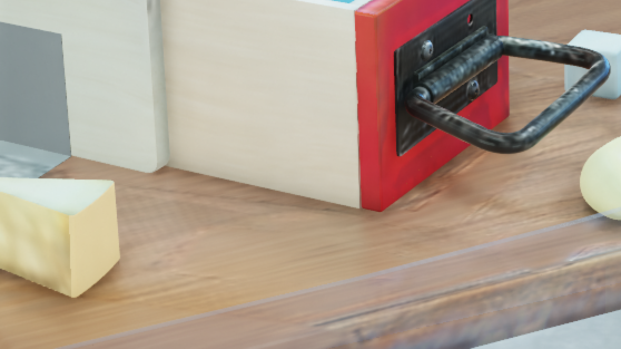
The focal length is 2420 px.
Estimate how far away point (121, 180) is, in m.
1.01
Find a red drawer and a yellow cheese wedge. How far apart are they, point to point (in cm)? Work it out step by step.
Red drawer: pixel (410, 75), depth ≈ 96.7 cm
Yellow cheese wedge: pixel (36, 229), depth ≈ 91.1 cm
Difference across the image ≈ 15.4 cm
Depth difference = 96.7 - 91.1 = 5.6 cm
Distance = sqrt(difference across the image^2 + depth difference^2) = sqrt(15.4^2 + 5.6^2) = 16.4 cm
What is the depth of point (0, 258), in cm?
93.0
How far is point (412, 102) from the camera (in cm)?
95.9
